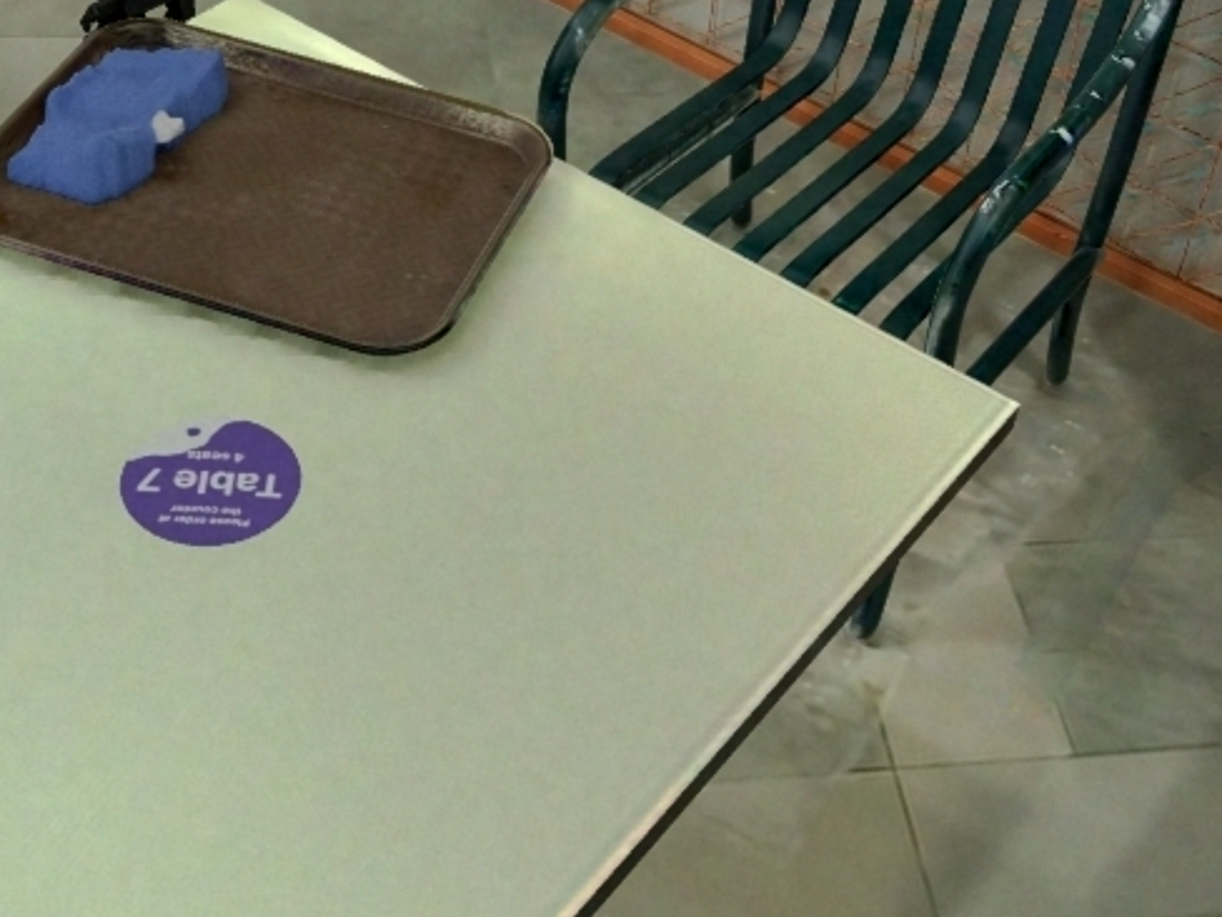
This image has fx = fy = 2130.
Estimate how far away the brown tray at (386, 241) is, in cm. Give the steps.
Actual size ≈ 41.3 cm
Edge pixels: (18, 108), (497, 251)
Size in the image = √((497 - 18)² + (251 - 108)²) = 500 px
Distance = focal length × actual size / size in the image = 2130 × 41.3 / 500 = 175.9 cm
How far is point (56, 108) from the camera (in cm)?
173.6
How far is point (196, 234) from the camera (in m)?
1.659
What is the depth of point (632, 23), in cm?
321.1
